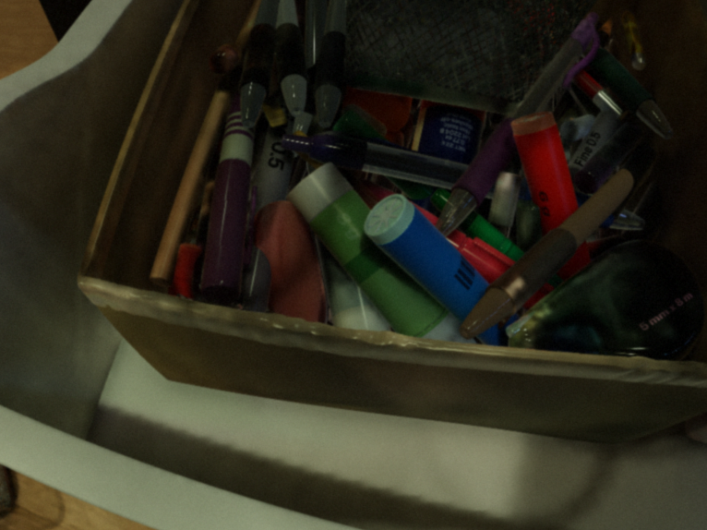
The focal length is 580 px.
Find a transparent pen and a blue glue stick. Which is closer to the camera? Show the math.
Transparent pen: pixel (398, 161), depth ≈ 19.3 cm
Blue glue stick: pixel (433, 249), depth ≈ 16.6 cm
Depths: 16.6 < 19.3
Closer to the camera: blue glue stick
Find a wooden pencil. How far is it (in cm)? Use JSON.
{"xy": [208, 141], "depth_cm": 19.5}
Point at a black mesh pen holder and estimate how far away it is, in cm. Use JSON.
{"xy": [413, 28], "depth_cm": 22.1}
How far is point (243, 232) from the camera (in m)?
0.180
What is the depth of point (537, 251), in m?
0.176
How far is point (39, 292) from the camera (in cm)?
16.1
